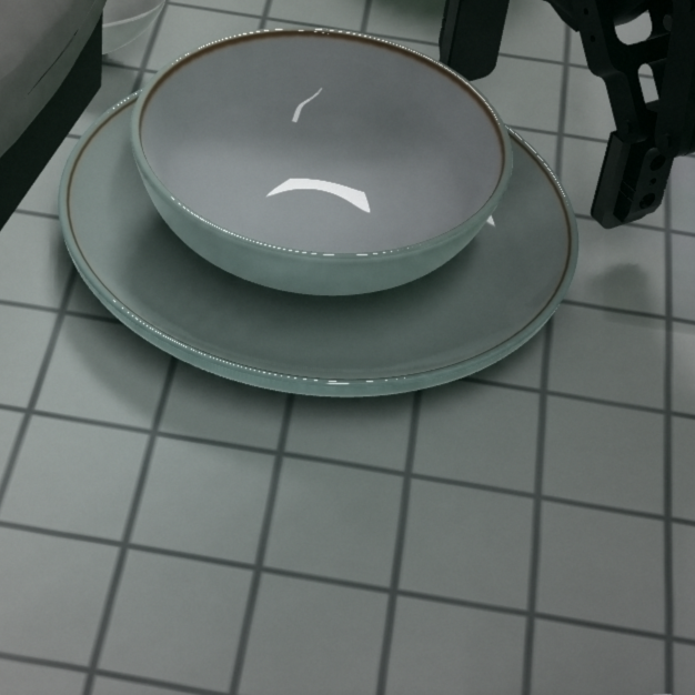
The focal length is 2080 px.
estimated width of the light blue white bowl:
0.123 m
